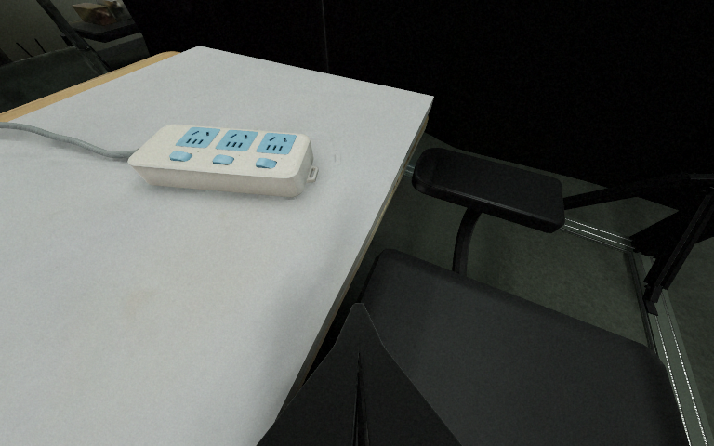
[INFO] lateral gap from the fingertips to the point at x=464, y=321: right 166 mm
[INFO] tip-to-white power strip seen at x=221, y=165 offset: left 127 mm, up 45 mm, forward 133 mm
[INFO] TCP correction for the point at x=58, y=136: left 345 mm, up 68 mm
